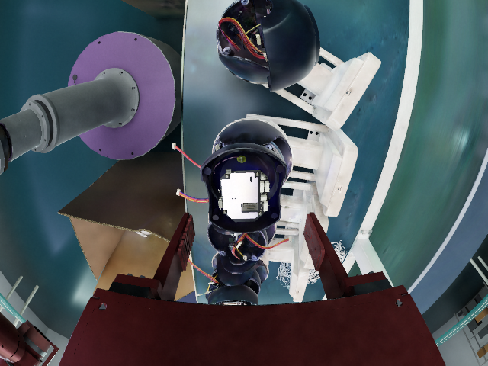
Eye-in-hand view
TCP correction for the cover at (287, 59) - 2.7 centimeters to the right, 12.6 centimeters up
fingertip distance (the dark rounded cover at (245, 202)) - 6.8 centimeters
the cover at (287, 59) depth along approach from fingertips - 2.5 centimeters
the spot at pixel (343, 77) horizontal side vs hand - right
fingertip move to the spot at pixel (330, 113) - 9.5 centimeters to the right, 7.6 centimeters up, 10.3 centimeters forward
the spot at pixel (372, 149) left-right offset from the gripper axis - 26.7 centimeters to the right
the spot at pixel (372, 149) distance along gripper axis - 25.4 centimeters
